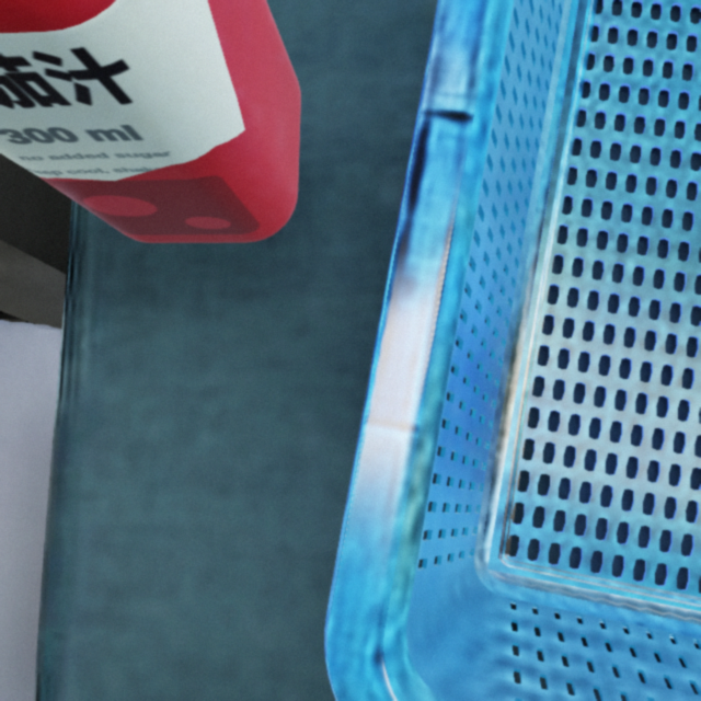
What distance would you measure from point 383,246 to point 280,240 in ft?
0.14

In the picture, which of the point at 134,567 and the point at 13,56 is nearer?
the point at 13,56

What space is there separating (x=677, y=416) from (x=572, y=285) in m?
0.06

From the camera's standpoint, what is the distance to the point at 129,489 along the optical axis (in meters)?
0.33

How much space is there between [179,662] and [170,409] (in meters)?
0.10

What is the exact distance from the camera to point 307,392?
32.4cm

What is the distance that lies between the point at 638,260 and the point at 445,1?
13.2 centimetres

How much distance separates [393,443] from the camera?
0.21 m

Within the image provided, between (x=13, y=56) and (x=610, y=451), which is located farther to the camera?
(x=610, y=451)

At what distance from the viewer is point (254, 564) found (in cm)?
31.6

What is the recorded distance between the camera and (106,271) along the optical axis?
343 millimetres

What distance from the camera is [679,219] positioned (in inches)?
12.27

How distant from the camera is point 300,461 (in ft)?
1.05

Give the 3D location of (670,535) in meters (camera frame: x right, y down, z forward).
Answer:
(0.117, 0.067, 0.299)

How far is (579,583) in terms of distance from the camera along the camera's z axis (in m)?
0.30

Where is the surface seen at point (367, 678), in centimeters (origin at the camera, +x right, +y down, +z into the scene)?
(0.4, 8.2, 20.4)

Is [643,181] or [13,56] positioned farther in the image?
[643,181]

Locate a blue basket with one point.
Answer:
(492,87)
